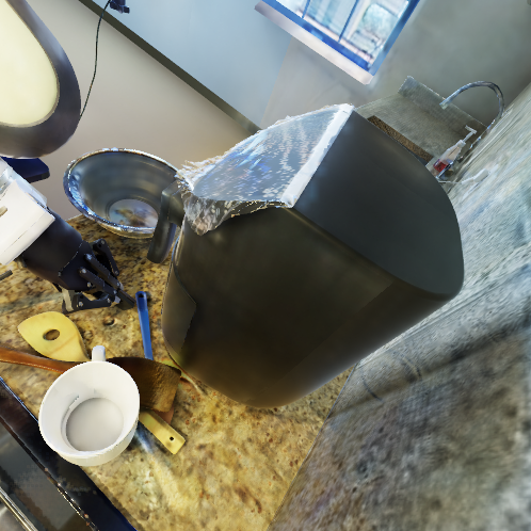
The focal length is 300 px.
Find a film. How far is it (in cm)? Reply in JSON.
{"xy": [254, 183], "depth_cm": 24.9}
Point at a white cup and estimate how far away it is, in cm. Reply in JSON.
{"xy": [87, 412], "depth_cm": 37.0}
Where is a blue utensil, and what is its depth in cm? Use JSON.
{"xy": [145, 334], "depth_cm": 48.9}
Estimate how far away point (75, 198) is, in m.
0.517
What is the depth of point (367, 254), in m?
0.216
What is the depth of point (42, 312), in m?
0.460
